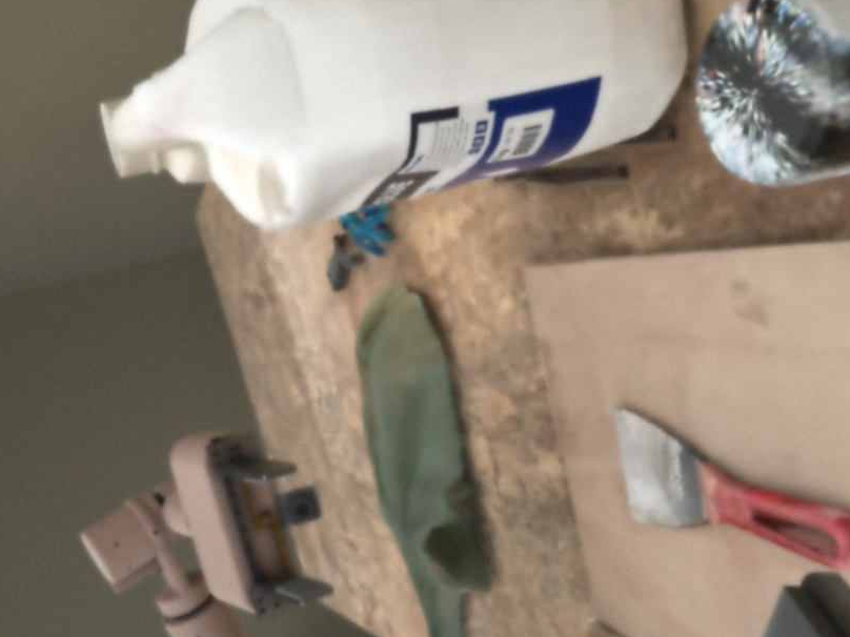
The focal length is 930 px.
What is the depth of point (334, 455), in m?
1.48
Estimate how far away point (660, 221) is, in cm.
54.0
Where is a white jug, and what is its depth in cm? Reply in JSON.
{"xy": [326, 136], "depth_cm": 41.0}
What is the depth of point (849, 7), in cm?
12.3
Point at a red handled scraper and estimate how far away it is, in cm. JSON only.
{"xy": [690, 481], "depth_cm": 55.8}
